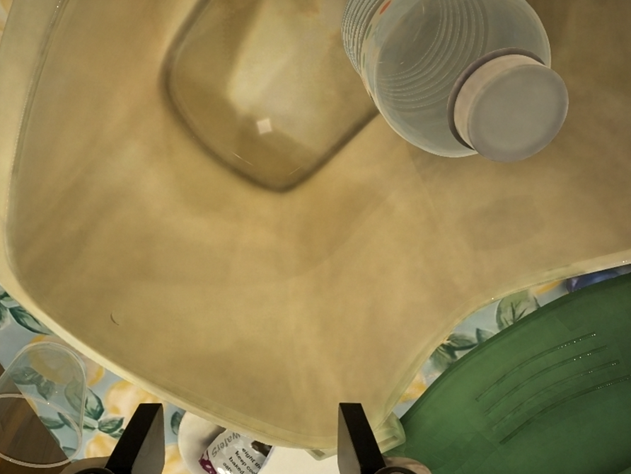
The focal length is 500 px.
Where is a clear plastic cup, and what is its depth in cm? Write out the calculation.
Pixel: (16, 408)
Endpoints: (0, 376), (81, 439)
Apparent span = √((81 - 0)² + (439 - 376)²) = 103 px
Real span ≈ 9.3 cm
Depth = focal length × real span / apparent span = 500 × 9.3 / 103 = 45.1 cm
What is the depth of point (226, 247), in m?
0.31
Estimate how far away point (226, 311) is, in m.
0.27
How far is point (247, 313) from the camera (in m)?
0.27
